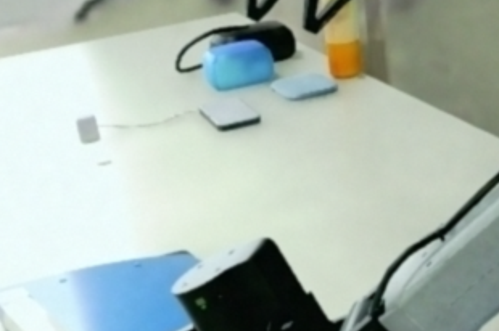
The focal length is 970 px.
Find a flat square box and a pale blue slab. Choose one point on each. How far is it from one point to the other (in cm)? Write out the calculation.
Flat square box: at (240, 111), depth ≈ 159.6 cm
Pale blue slab: at (287, 87), depth ≈ 168.5 cm
Difference across the image ≈ 9.5 cm
Depth difference = 168.5 - 159.6 = 8.9 cm
Distance = √(difference across the image² + depth difference²) = √(9.5² + 8.9²) = 13.0 cm
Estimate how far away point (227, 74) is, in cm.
175.8
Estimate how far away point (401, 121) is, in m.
1.49
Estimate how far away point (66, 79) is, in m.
2.01
